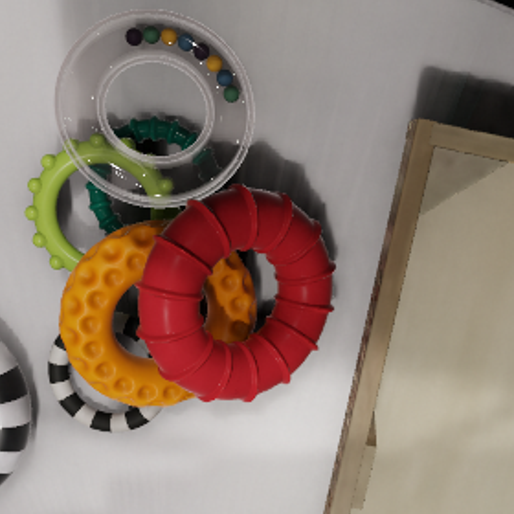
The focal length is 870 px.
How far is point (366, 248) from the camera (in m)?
0.407
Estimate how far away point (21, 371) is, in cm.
41.9
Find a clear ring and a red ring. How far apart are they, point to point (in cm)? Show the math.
Clear ring: pixel (147, 175), depth ≈ 35.7 cm
Red ring: pixel (171, 276), depth ≈ 34.4 cm
Offset in the image plane ≈ 4.5 cm
Depth offset = 35.7 - 34.4 = 1.3 cm
Total distance = √(offset in the image plane² + depth offset²) = √(4.5² + 1.3²) = 4.7 cm
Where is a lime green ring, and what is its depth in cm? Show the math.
Position in the image: (37, 186)
Opposite edges: (48, 154), (56, 269)
Apparent size = √((56 - 48)² + (269 - 154)²) = 115 px
Real size ≈ 5.0 cm
Distance = focal length · real size / apparent size = 870 · 5.0 / 115 = 37.8 cm
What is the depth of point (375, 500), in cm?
43.8
